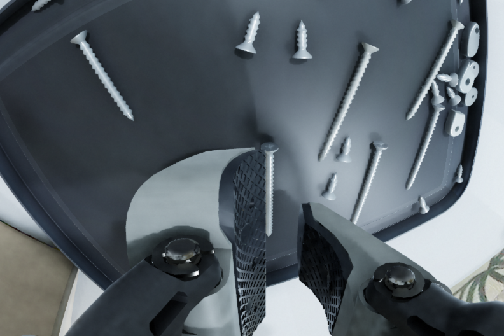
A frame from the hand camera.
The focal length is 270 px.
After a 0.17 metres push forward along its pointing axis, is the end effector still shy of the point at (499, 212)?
no
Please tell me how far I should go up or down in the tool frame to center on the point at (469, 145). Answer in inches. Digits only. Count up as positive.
0.6
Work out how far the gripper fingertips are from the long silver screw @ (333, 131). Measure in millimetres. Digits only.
36
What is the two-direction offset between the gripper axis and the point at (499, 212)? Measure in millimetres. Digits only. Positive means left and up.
[-230, -69]
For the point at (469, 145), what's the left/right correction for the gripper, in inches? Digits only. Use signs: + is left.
-4.3
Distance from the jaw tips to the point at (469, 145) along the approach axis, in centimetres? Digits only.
3.6
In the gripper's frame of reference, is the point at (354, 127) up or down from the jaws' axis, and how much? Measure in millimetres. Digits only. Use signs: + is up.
28
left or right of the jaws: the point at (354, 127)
right
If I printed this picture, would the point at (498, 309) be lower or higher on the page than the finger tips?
lower
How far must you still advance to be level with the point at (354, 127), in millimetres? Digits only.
18
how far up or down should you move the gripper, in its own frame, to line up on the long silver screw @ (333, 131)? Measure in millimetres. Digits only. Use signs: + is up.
27
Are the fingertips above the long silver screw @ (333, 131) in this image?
no
